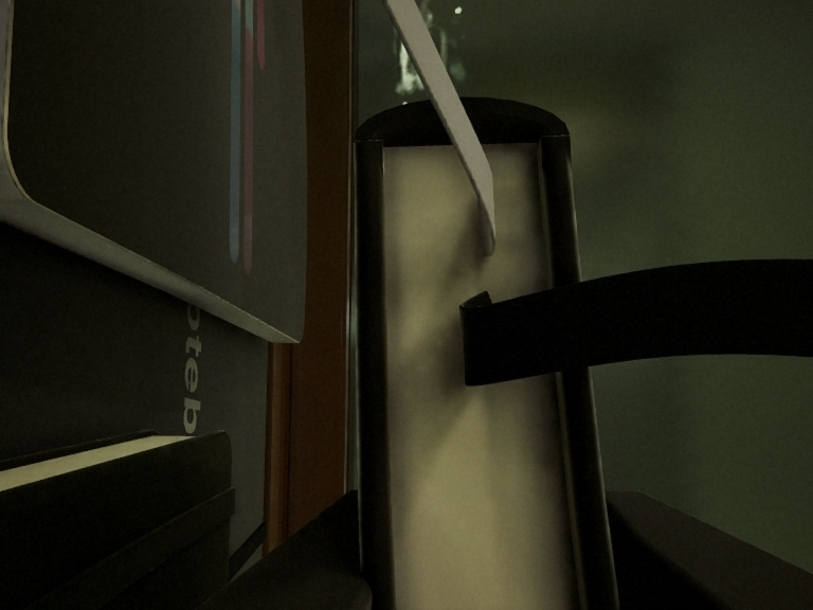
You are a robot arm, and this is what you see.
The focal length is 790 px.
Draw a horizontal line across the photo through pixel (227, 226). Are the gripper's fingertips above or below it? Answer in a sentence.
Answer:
The gripper's fingertips appear below pixel (227, 226) in the photo.
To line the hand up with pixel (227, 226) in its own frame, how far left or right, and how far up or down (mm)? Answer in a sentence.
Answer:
It's 48 mm to the left and 15 mm up in the gripper's frame.
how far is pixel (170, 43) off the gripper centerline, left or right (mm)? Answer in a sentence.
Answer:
With respect to the gripper tips, the lateral displacement of pixel (170, 43) is 50 mm to the left.
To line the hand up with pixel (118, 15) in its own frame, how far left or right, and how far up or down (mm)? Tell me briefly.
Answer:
Go 52 mm to the left and 55 mm up.
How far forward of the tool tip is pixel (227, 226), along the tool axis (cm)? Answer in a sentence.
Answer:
Pixel (227, 226) lies ahead of the gripper tips, along the gripper axis, by 11.7 cm.
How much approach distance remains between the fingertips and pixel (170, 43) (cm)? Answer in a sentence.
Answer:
Projected onto the approach axis, the distance from the fingertips to pixel (170, 43) comes to 9.0 cm.
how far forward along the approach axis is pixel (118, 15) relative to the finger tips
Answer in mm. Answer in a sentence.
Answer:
Moving straight along its axis, the tool tip reaches the level of pixel (118, 15) after 66 mm.
